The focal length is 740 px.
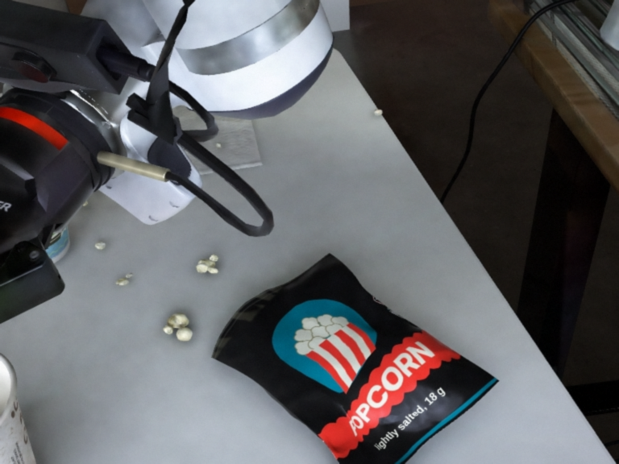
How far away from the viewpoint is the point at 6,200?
1.338 feet

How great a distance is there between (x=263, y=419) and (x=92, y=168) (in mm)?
213

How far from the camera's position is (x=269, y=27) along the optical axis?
0.419m

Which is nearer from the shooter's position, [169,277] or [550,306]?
[169,277]

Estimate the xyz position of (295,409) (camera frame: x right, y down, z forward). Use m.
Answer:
(-0.009, 0.119, 0.494)

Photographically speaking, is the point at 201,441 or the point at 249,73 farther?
the point at 201,441

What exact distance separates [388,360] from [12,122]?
10.79 inches

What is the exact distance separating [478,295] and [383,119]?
0.292 m

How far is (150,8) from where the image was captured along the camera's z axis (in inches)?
16.75

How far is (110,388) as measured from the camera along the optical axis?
1.806 feet

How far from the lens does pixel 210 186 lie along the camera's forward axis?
747 millimetres

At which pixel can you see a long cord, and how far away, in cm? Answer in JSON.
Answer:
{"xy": [534, 16], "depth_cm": 99.1}

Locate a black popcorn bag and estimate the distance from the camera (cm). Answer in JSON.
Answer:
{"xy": [353, 399], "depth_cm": 49.3}

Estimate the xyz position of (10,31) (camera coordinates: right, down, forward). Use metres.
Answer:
(-0.146, -0.098, 0.362)

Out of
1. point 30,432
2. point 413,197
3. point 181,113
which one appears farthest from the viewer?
point 181,113

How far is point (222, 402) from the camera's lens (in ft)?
1.756

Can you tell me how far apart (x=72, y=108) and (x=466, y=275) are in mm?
353

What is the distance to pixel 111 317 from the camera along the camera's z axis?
609 millimetres

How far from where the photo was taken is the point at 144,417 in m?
0.528
